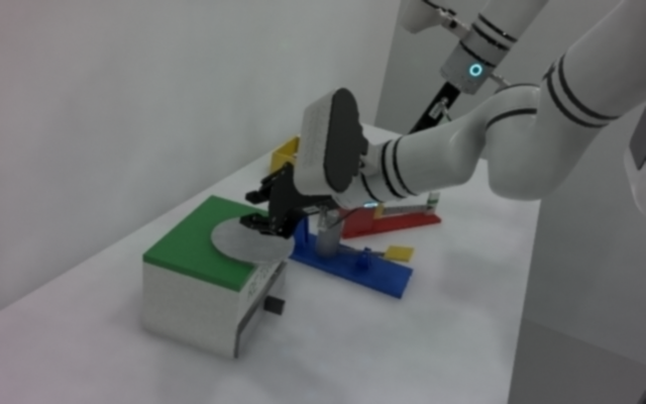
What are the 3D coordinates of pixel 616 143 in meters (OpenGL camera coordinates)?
(0.945, 0.187, -1.696)

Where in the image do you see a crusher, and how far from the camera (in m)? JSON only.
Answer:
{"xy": [379, 274], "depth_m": 0.827}

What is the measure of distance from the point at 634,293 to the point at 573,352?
300 mm

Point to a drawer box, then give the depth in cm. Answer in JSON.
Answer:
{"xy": [202, 301], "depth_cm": 60.8}

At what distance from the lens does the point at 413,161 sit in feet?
1.536

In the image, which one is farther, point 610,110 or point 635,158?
point 635,158

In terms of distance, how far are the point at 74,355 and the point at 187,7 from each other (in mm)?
514

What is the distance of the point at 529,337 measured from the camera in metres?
1.956

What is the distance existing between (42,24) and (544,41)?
152.0 cm

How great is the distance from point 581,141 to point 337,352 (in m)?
0.418

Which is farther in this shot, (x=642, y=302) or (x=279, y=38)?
(x=642, y=302)

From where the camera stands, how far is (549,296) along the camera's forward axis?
1980mm

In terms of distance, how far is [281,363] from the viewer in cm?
64.5

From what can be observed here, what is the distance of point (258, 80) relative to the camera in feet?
3.524

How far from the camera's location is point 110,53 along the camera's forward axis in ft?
2.255

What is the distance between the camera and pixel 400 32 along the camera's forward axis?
1844mm

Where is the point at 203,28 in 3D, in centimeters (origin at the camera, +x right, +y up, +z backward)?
(-19.3, 28.0, -85.1)

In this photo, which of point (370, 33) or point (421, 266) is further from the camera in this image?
point (370, 33)

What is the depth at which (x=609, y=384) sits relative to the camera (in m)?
1.802
